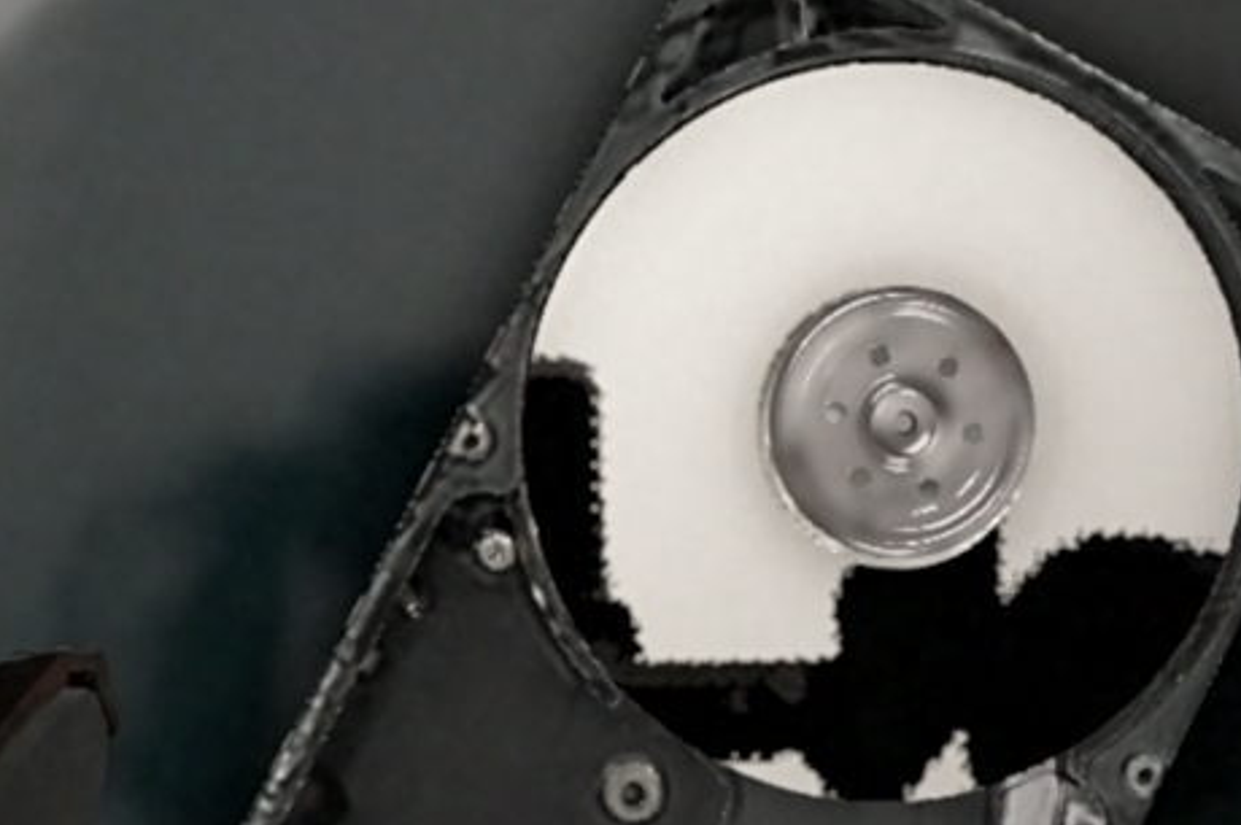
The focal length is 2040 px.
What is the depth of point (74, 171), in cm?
17.1
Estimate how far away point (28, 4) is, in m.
0.170
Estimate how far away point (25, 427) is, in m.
0.171
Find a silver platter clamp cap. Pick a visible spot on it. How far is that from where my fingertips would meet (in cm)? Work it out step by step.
Where the fingertips would meet: at (885, 669), depth ≈ 11.2 cm
Silver platter clamp cap: at (883, 432), depth ≈ 17.5 cm
Forward = object depth - fingertip depth = 17.5 - 11.2 = 6.3 cm
Right of the fingertips ≈ 0.1 cm
Down from the fingertips ≈ -1.1 cm
Straight-line distance = √(forward² + right² + down²) = √(6.3² + 0.1² + (-1.1)²) = 6.4 cm
